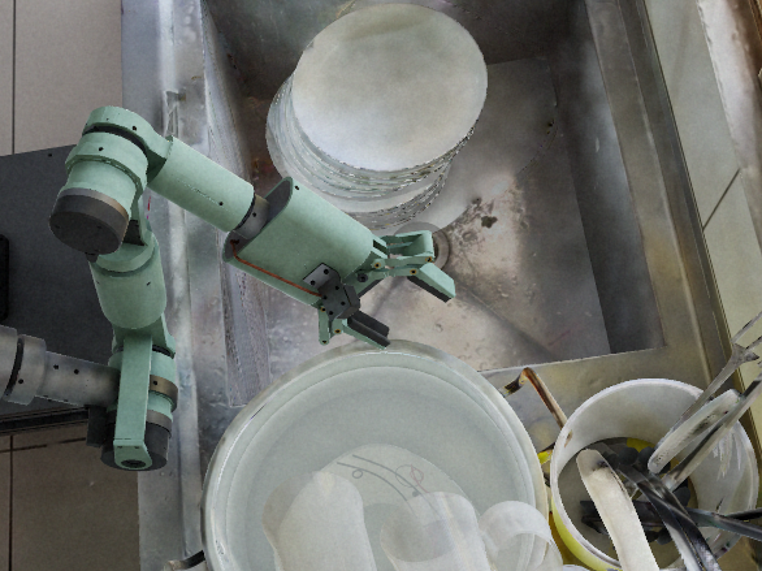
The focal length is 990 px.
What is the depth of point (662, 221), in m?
1.152
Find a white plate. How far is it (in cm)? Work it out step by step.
Position in the image: (384, 98)
Edge pixels: (292, 87), (487, 87)
Size in pixels = 487 - 292 = 195 px
True size: about 26.9 cm
Depth = focal length * true size / size in pixels = 990 * 26.9 / 195 = 136.6 cm
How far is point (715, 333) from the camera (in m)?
1.064
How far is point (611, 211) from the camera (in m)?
1.282
